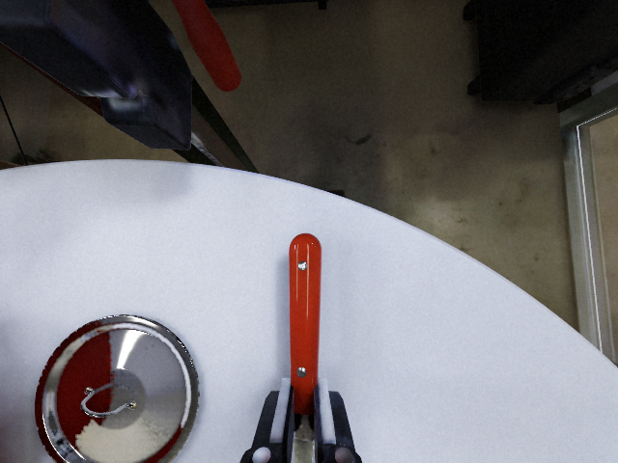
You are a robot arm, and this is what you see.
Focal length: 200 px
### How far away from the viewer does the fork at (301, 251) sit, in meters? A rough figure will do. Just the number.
0.10

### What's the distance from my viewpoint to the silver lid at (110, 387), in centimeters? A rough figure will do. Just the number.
12

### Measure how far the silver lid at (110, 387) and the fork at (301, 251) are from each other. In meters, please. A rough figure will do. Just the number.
0.15

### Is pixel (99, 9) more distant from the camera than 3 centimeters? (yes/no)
Yes.

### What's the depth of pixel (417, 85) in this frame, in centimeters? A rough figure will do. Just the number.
92

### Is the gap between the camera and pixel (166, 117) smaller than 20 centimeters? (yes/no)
Yes.

